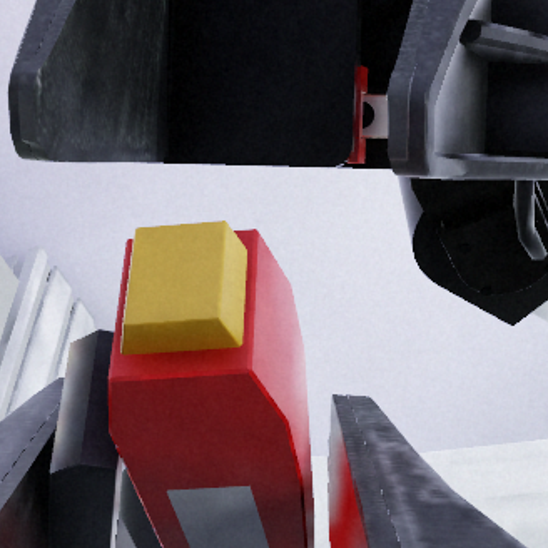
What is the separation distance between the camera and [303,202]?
80.7 centimetres

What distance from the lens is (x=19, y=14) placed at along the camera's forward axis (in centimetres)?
73.4

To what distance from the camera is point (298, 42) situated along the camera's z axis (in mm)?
262

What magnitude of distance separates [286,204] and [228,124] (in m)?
0.541

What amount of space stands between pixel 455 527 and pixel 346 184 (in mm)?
703

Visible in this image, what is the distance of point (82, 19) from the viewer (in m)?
0.208

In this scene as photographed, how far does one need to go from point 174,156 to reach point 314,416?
2.159ft

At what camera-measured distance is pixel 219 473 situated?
0.368ft

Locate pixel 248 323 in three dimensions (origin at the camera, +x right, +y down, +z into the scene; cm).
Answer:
(-0.2, 0.4, 10.3)

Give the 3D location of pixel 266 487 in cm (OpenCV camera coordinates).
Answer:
(-0.1, 2.0, 11.4)

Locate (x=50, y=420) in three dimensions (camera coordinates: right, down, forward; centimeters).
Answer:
(-2.3, 1.5, 12.9)

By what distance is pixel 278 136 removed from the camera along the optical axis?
0.264 metres

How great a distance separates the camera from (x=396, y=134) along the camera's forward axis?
0.177 metres

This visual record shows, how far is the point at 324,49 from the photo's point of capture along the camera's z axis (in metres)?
0.260

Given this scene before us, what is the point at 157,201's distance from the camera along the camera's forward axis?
806 millimetres

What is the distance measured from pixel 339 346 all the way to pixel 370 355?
2.3cm
